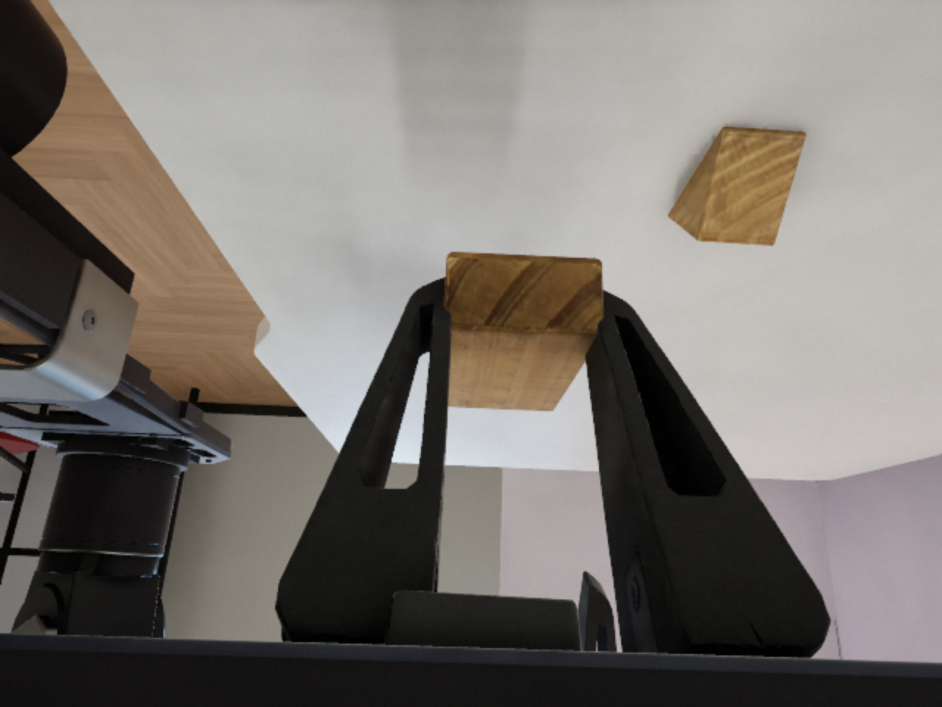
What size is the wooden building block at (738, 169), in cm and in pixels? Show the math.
True size ≈ 3.4 cm
Endpoints: (717, 243), (751, 128)
Size in pixels = √((751 - 717)² + (243 - 128)²) = 120 px
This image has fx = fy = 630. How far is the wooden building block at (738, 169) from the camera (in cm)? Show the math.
Distance from the camera = focal length · true size / size in pixels = 630 · 3.4 / 120 = 17.9 cm
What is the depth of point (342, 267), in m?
0.275
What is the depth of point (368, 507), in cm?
7.7
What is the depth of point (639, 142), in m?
0.189
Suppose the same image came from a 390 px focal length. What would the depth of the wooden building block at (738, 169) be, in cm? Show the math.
Distance from the camera = focal length · true size / size in pixels = 390 · 3.4 / 120 = 11.1 cm
